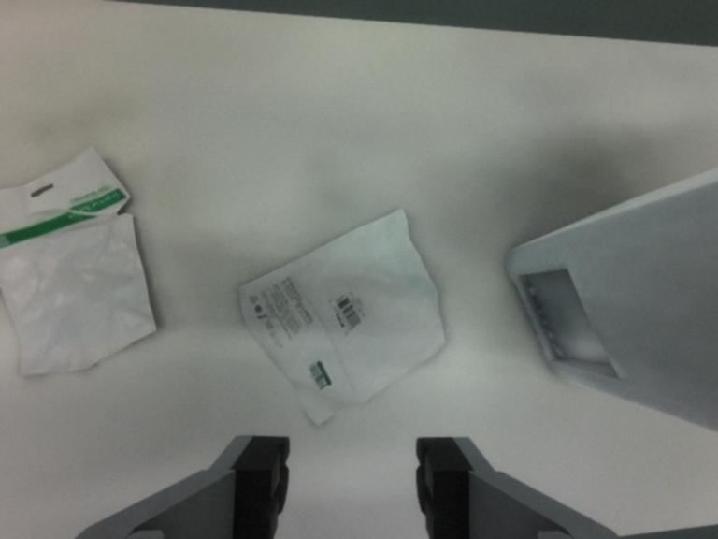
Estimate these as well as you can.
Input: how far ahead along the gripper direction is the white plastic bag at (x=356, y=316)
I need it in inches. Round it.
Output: 8
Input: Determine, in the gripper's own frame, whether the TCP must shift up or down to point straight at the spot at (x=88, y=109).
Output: up
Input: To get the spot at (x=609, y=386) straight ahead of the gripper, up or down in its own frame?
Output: down
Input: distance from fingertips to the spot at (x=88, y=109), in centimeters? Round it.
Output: 42
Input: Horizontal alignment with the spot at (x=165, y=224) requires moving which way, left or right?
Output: left
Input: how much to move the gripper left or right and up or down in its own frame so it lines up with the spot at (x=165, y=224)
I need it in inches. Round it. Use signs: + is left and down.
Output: (8, -5)
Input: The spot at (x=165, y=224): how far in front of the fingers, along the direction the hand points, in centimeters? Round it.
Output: 20
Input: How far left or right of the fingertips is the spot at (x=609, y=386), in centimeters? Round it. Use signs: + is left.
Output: -22
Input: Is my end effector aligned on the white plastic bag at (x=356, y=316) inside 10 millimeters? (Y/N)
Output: N
